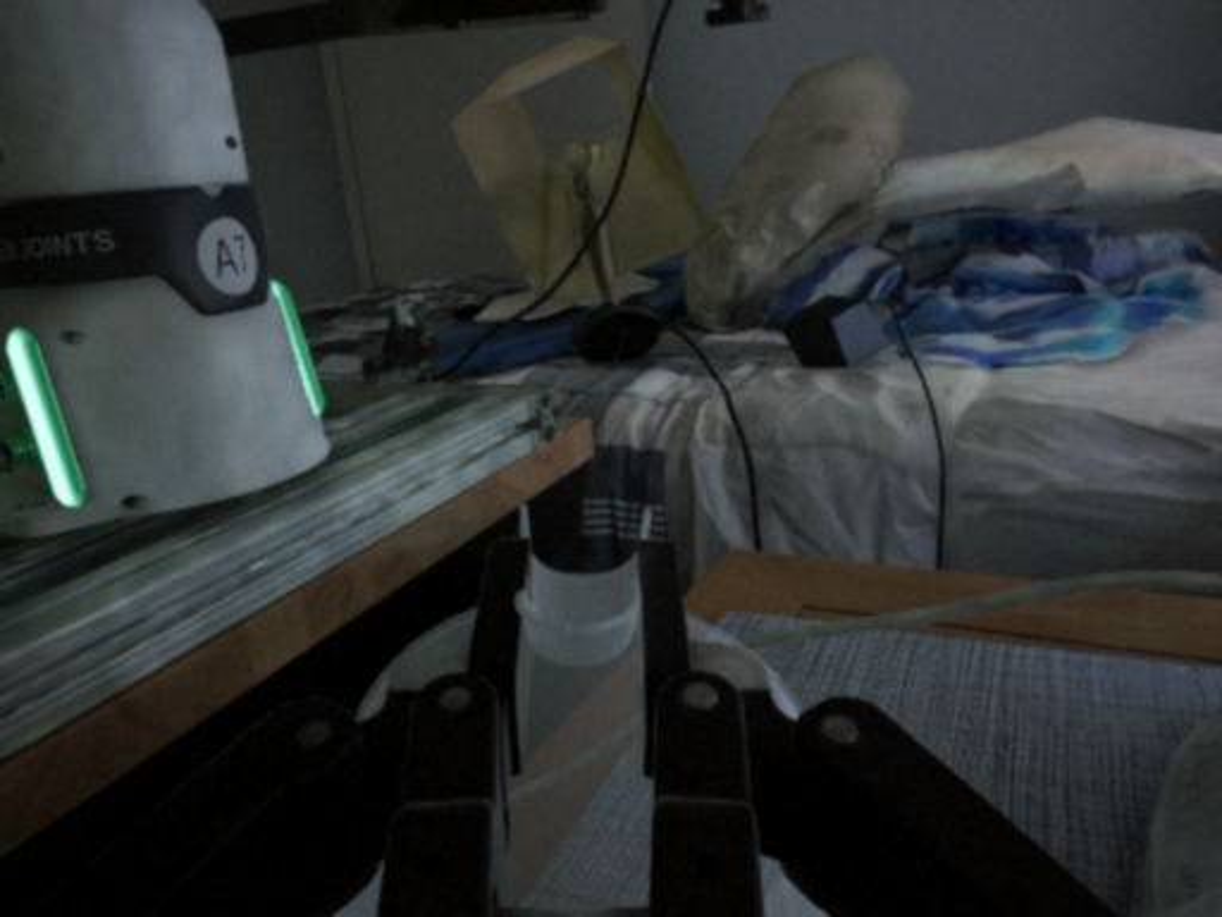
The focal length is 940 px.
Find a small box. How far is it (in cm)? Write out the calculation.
Pixel: (836, 335)
Edge pixels: (797, 356), (871, 312)
Size in pixels = sqrt((871 - 797)**2 + (356 - 312)**2) = 86 px
Actual size ~ 10.0 cm
Distance from the camera = focal length * actual size / size in pixels = 940 * 10.0 / 86 = 109.3 cm
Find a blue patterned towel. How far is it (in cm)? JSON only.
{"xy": [939, 337], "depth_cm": 114.4}
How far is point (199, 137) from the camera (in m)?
0.421
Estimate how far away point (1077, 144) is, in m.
1.187
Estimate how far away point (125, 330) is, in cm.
41.4
